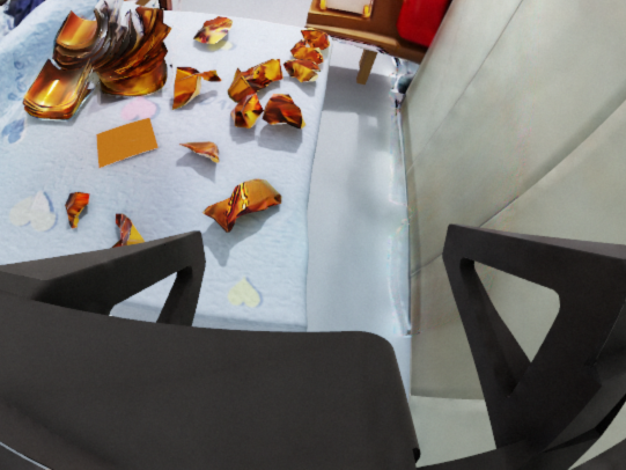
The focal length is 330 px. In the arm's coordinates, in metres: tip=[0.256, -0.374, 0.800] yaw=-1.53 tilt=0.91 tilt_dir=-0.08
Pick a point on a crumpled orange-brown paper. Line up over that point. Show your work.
Crumpled orange-brown paper: pixel (250, 202)
Spot straight below the gripper: (258, 350)
Error right in the image ≈ -0.036 m
Error up in the image ≈ 0.172 m
Image right, in the arm's axes = (cos(yaw), sin(yaw)) = (cos(-1.53), sin(-1.53)) = (0.041, -0.999)
Image up, in the arm's axes = (-sin(yaw), cos(yaw)) = (0.999, 0.041)
Move = error right * image right + error up * image up = -0.036 * (0.041, -0.999) + 0.172 * (0.999, 0.041) = (0.170, 0.043) m
Goal = tip + move = (0.256, -0.374) + (0.170, 0.043) = (0.426, -0.331) m
Length of the move = sqrt(0.170^2 + 0.043^2) = 0.175 m
Already lined up (within 0.02 m)? 0.175 >= 0.02, so no
